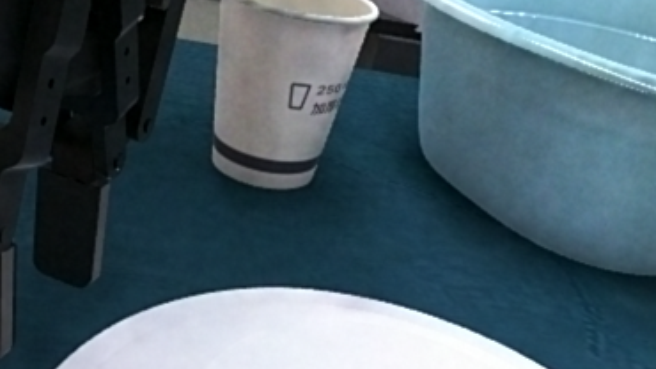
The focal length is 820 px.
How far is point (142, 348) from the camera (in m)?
0.263
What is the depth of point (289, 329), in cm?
26.2
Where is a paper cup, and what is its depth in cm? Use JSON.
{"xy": [265, 117], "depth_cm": 37.2}
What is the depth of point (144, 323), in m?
0.282
